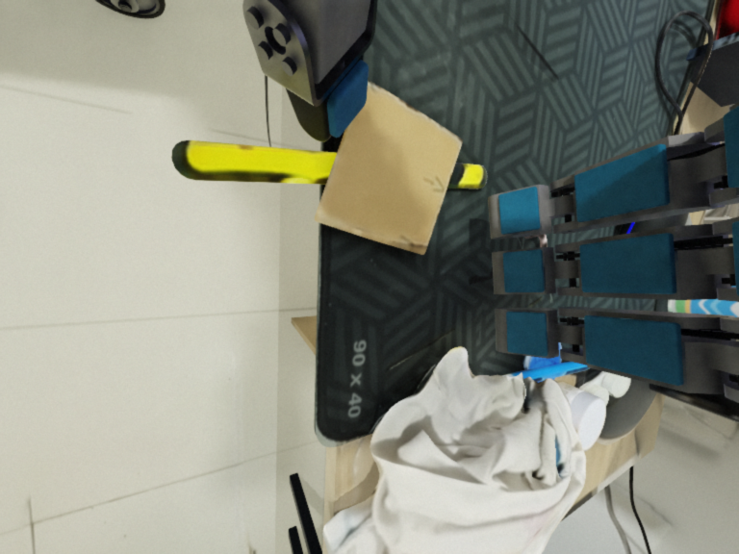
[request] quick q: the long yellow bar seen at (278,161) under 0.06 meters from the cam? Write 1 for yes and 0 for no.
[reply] 0
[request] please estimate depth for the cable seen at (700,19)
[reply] 0.269 meters.
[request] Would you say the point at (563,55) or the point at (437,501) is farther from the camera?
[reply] The point at (563,55) is deeper.
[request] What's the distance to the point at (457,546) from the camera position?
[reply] 0.142 meters or so.
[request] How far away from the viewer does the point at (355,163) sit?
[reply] 0.138 meters from the camera.
